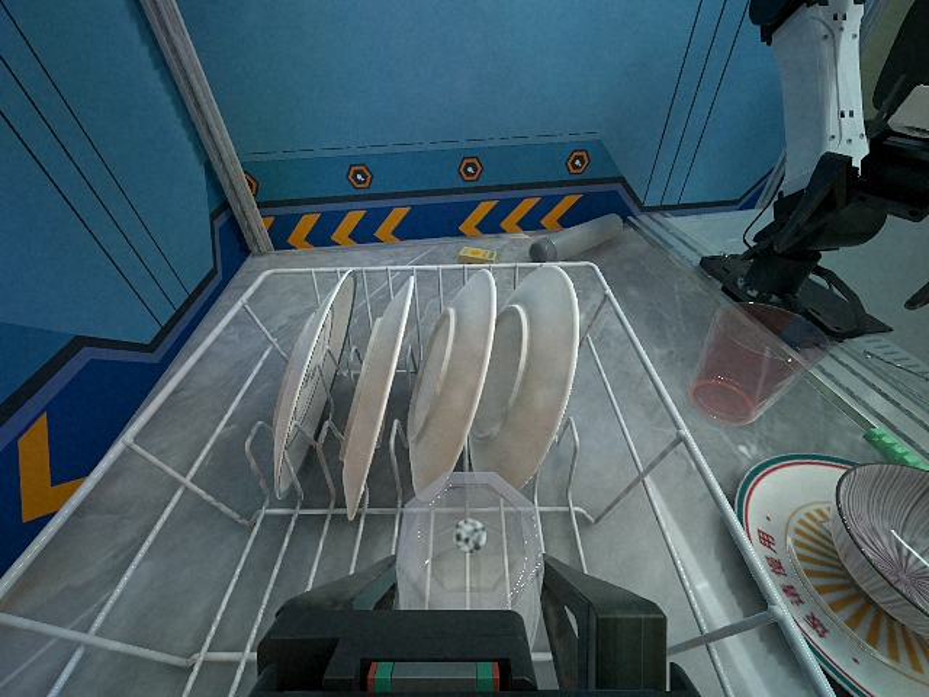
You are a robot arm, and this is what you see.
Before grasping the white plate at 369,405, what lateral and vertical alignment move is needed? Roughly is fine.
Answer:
6 centimeters left, then 7 centimeters up
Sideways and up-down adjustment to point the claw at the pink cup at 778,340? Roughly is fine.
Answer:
29 centimeters right, then 11 centimeters up
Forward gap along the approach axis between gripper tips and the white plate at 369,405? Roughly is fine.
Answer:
3 centimeters
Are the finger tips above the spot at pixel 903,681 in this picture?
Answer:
yes
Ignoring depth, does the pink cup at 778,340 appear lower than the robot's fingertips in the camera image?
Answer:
no
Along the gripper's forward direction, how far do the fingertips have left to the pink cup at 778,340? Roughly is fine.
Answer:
16 centimeters
